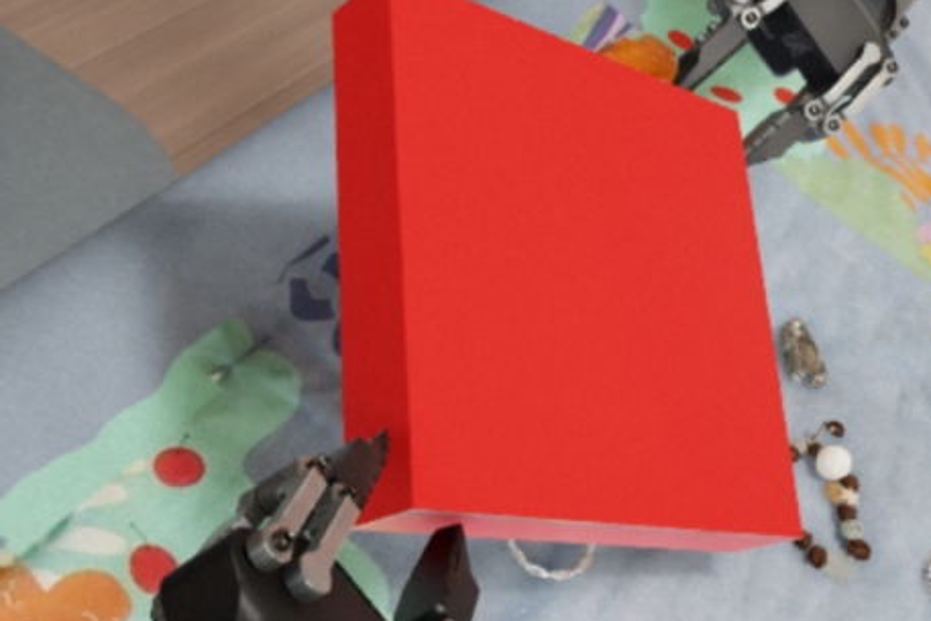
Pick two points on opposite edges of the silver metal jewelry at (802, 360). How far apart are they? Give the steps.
True size ≈ 3.9 cm
Opposite edges: (787, 322), (812, 384)
Apparent size = √((812 − 787)² + (384 − 322)²) = 67 px
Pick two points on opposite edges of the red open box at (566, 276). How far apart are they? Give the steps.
True size ≈ 20.6 cm
Opposite edges: (560, 39), (574, 543)
Apparent size = √((574 − 560)² + (543 − 39)²) = 504 px
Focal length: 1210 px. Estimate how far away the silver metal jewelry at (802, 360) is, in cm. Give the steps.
Depth = focal length × true size ÷ apparent size = 1210 × 3.9 ÷ 67 = 70.4 cm
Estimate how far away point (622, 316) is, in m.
0.473
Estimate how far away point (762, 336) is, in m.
0.531
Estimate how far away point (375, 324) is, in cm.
41.3
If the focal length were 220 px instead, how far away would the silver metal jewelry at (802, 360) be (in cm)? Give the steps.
Depth = focal length × true size ÷ apparent size = 220 × 3.9 ÷ 67 = 12.8 cm
